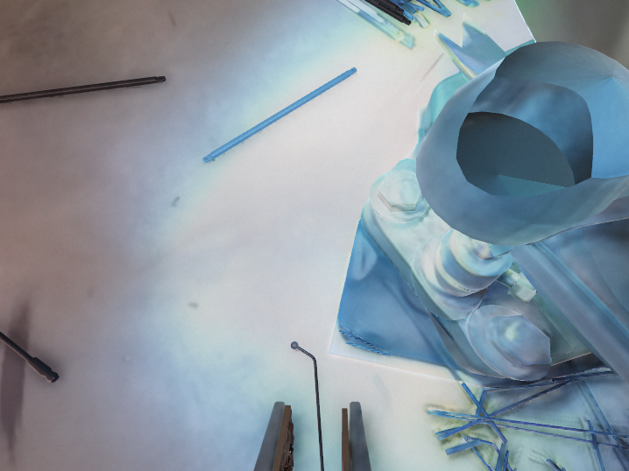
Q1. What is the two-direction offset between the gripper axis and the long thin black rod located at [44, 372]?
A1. Left 11.0 cm, up 1.6 cm.

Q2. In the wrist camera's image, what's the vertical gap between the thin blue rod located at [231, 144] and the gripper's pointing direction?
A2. Up 10.4 cm.

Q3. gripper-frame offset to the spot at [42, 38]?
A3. Left 16.7 cm, up 16.5 cm, forward 11.6 cm.

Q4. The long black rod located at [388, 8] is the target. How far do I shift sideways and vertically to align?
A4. Right 3.8 cm, up 18.4 cm.

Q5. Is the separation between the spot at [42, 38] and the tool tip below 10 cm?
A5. No.

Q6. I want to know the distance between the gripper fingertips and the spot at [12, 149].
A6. About 20.4 cm.

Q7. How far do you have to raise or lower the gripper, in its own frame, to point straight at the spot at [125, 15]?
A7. Up 18.1 cm.

